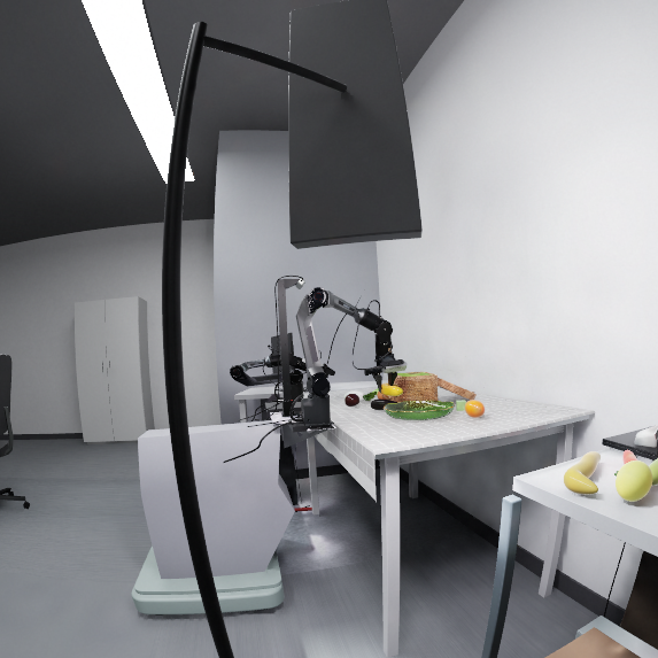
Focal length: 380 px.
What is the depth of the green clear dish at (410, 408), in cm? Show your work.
Actual span ~ 22.6 cm
Edges: (383, 409), (453, 409)
Span in the image = 453 - 383 = 70 px
Depth = focal length * actual span / span in the image = 380 * 22.6 / 70 = 122.7 cm
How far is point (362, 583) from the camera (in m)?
1.417
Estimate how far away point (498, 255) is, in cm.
152.4
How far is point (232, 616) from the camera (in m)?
1.182
